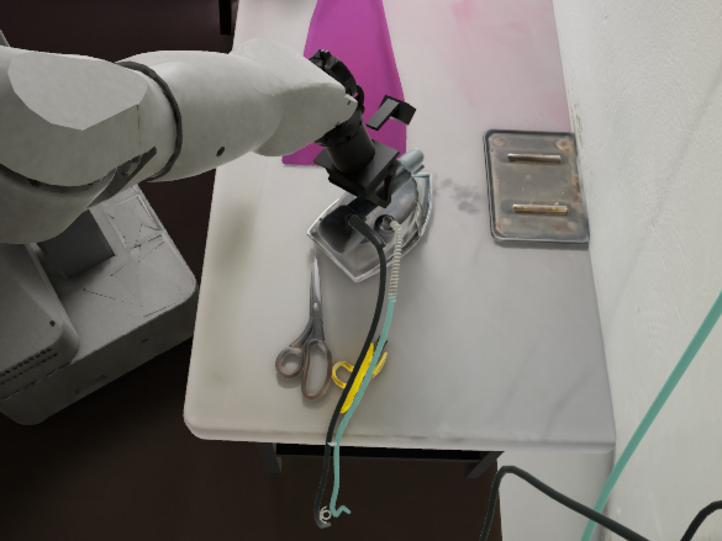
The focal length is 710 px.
What's the distance to the steam hose located at [370, 370] from the camera position?
[1] 19.3 in
[2] 36.0 in
Answer:
2
Let me know how far beyond the black iron power cord located at [367, 231] the iron rest plate located at [541, 191] sits along the viewing direction.
[1] 29.1 in
[2] 9.9 in
[3] 17.0 in
[4] 5.8 in
Answer:
2
which one closer to camera, the point at [163, 58] or the scissors located at [298, 344]?
[1] the point at [163, 58]
[2] the scissors located at [298, 344]
Answer:
1
How far is it from the point at [120, 338] over to the steam hose located at [370, 370]?
[1] 32.0 in
[2] 60.7 in
Answer:
1
The point at [120, 338] is how far from the camera?
[1] 30.0 in
[2] 42.5 in
[3] 60.2 in
Answer:
3
